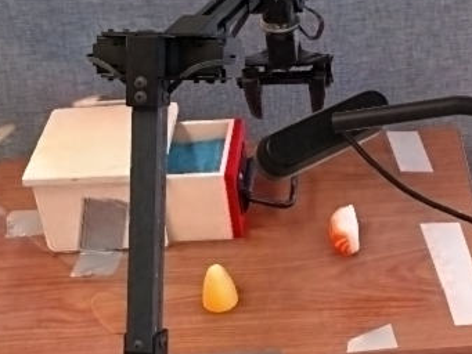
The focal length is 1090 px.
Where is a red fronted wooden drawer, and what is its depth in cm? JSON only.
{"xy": [205, 194], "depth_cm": 114.4}
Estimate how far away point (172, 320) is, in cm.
107.2
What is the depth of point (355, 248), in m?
1.135
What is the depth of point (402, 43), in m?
1.284
